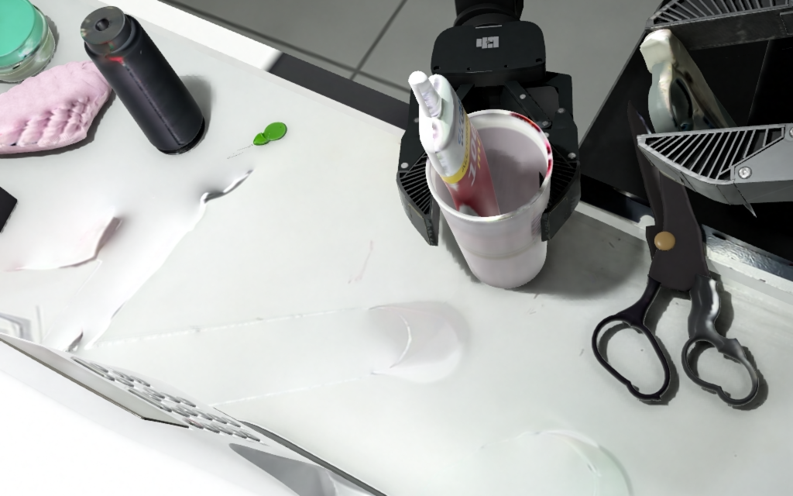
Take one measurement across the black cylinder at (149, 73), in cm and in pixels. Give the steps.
Actual span ≈ 4.3 cm
Edge pixels: (118, 97), (168, 61)
Span in the image = sqrt((168 - 118)^2 + (97 - 61)^2) = 62 px
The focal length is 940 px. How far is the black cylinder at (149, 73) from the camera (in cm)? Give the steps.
Depth = focal length * actual span / span in the image = 940 * 4.3 / 62 = 65.2 cm
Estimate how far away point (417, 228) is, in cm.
58.9
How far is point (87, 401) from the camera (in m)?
0.342
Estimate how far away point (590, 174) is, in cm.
124.8
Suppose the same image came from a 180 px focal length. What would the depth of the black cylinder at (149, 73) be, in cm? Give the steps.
Depth = focal length * actual span / span in the image = 180 * 4.3 / 62 = 12.5 cm
